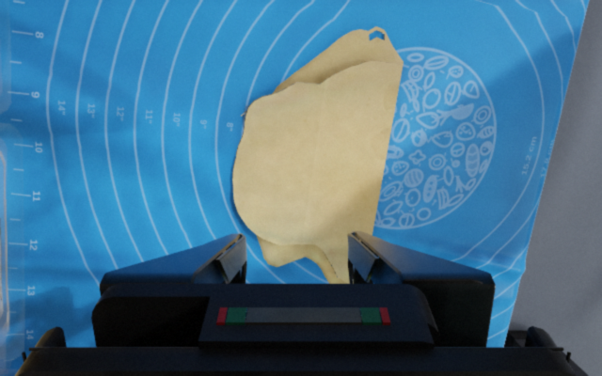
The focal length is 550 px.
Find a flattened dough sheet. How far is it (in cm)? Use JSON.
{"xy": [335, 143], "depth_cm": 28.2}
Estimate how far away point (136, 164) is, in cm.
26.8
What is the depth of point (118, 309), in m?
0.12
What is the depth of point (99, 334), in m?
0.12
